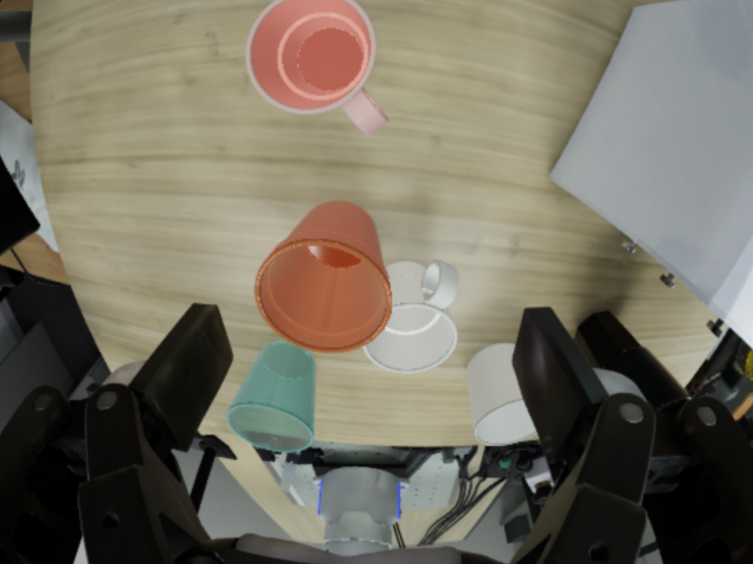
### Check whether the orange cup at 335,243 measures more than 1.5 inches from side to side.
Yes.

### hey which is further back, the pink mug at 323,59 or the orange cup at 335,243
The pink mug, it's more distant.

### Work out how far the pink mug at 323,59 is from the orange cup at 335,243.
They're about 4.8 inches apart.

